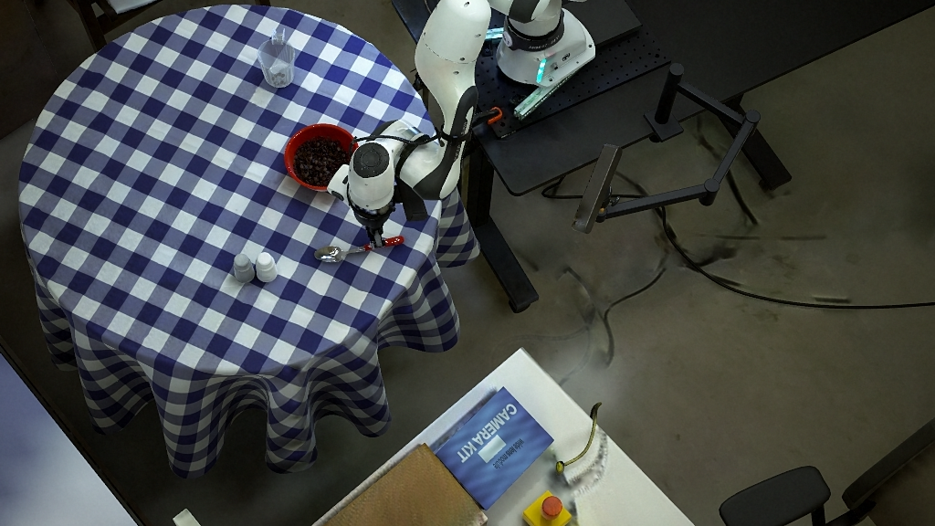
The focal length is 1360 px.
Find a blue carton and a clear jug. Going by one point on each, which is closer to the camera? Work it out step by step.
Blue carton: at (490, 443), depth ≈ 264.1 cm
Clear jug: at (281, 50), depth ≈ 303.7 cm
Comparison: 264.1 < 303.7
Closer: blue carton
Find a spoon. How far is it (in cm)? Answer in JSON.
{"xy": [328, 257], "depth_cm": 286.6}
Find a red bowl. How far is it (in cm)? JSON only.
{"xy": [335, 131], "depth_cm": 295.4}
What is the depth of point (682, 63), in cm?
311.8
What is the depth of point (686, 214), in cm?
380.5
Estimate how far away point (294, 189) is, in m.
2.941
